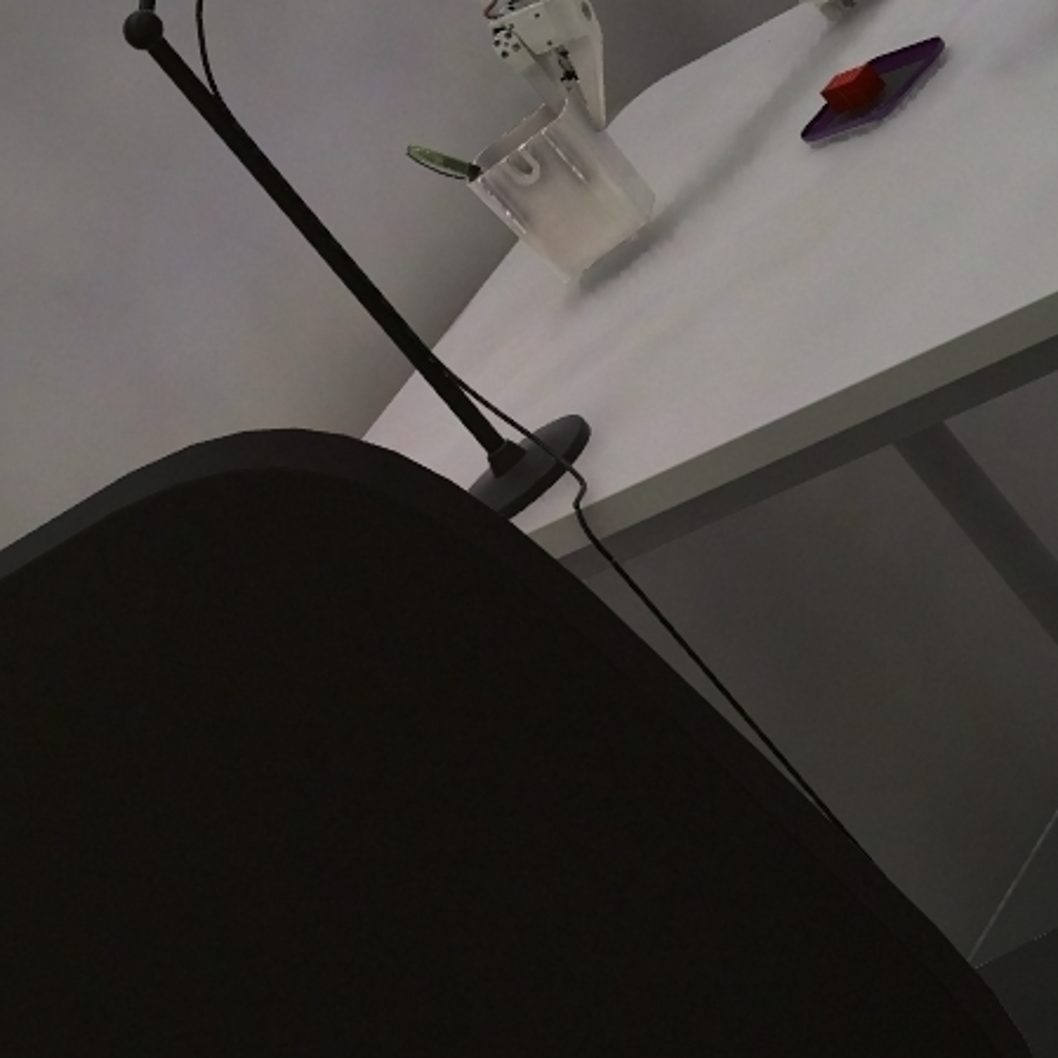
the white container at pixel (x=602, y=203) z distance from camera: 373 centimeters
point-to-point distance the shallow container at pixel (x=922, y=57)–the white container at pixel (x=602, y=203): 25 centimeters
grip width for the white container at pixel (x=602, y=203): 9 centimeters
